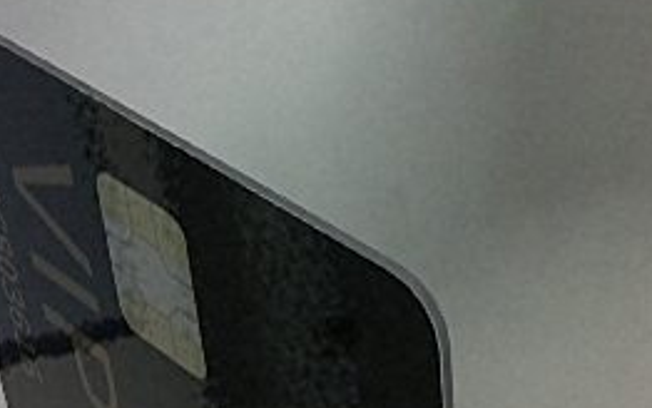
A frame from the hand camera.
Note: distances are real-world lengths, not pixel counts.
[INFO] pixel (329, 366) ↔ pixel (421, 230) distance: 0.119 meters
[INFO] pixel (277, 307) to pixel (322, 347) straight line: 0.004 meters
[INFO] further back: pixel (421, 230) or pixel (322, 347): pixel (421, 230)
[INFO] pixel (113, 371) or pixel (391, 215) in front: pixel (113, 371)
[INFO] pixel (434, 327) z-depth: 0.075 meters
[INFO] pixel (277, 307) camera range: 0.086 meters
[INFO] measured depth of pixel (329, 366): 0.084 meters
